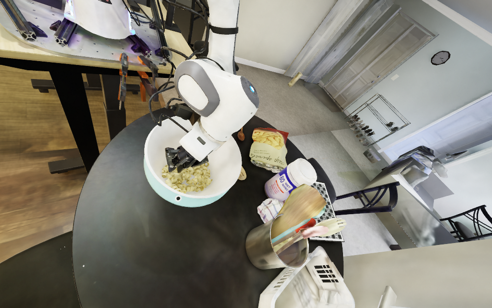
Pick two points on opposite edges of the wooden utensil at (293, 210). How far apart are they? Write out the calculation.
Physical span ≈ 9.2 cm
Edges: (287, 198), (300, 223)
Span in the image = √((300 − 287)² + (223 − 198)²) = 28 px
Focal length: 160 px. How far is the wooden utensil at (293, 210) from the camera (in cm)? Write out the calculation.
Depth = focal length × physical span / span in the image = 160 × 9.2 / 28 = 52.6 cm
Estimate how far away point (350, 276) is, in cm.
85.8
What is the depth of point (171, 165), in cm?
47.6
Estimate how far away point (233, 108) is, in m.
0.330
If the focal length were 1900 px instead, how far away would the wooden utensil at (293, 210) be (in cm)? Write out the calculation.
Depth = focal length × physical span / span in the image = 1900 × 9.2 / 28 = 624.3 cm
